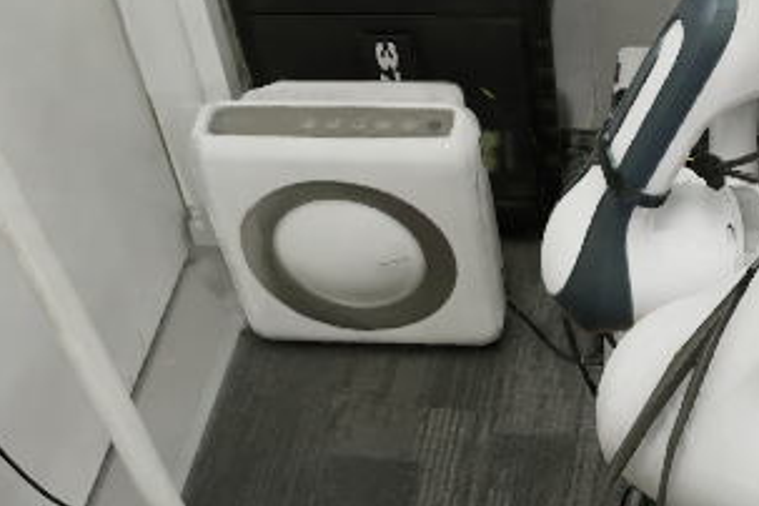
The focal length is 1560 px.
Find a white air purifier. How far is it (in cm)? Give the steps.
Pixel: (392, 249)
Opposite edges: (208, 212), (495, 212)
Size in the image = 495 - 208 = 287 px
Real size: about 42.7 cm
Depth = focal length * real size / size in the image = 1560 * 42.7 / 287 = 232.1 cm
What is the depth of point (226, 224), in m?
2.33
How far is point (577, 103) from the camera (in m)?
2.80
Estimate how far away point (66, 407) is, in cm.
228.9
